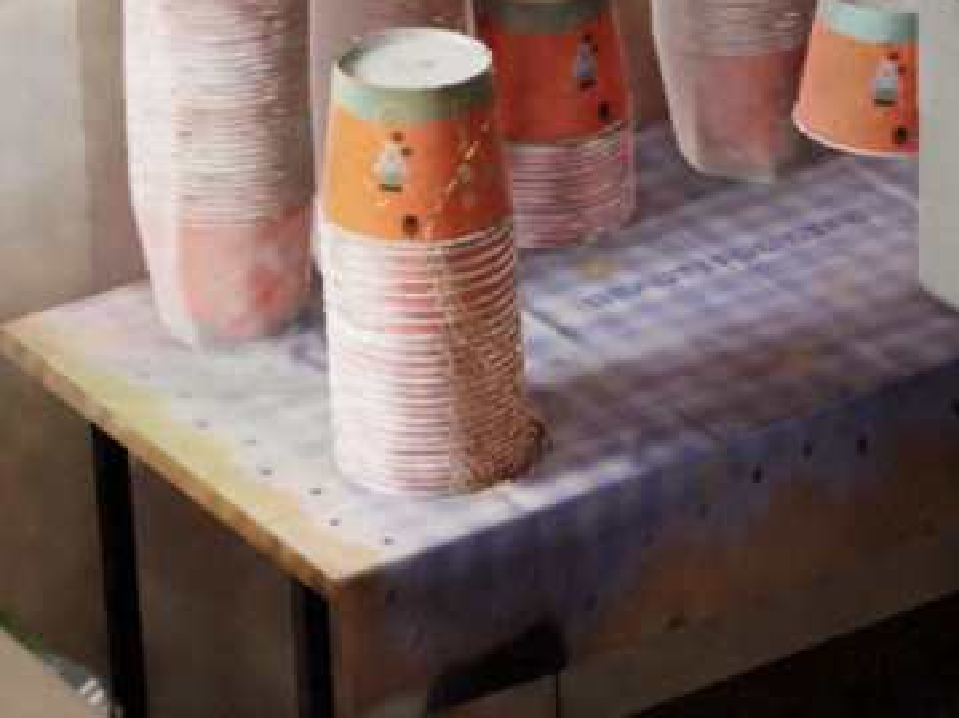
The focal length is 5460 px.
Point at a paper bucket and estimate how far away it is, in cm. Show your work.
Position in the image: (383, 150)
Edges: (325, 141), (501, 141)
Size in the image = 501 - 325 = 176 px
Actual size ~ 14.6 cm
Distance = focal length * actual size / size in the image = 5460 * 14.6 / 176 = 452.9 cm
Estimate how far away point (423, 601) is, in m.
4.547
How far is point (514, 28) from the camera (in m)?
4.954
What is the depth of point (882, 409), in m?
4.776
